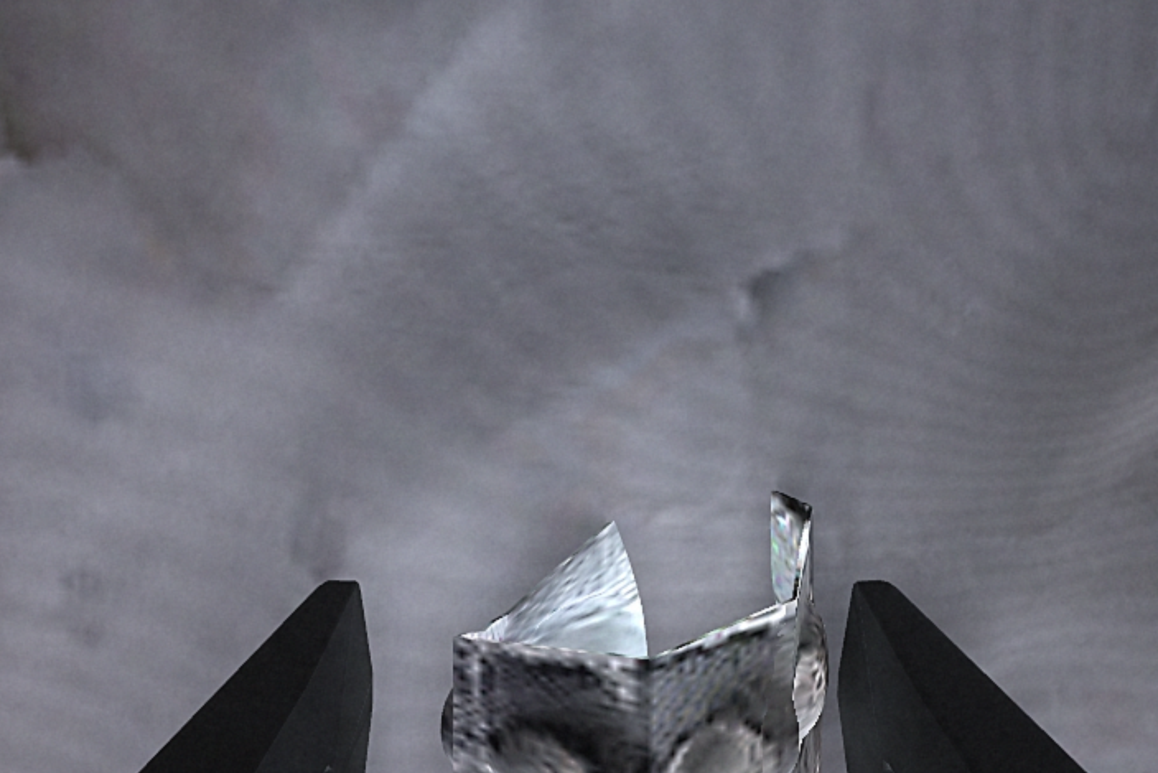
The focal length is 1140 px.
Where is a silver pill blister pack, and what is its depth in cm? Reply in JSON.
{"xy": [676, 752], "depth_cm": 8.5}
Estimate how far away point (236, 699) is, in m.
0.08
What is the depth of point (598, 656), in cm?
8.4
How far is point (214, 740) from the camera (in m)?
0.07
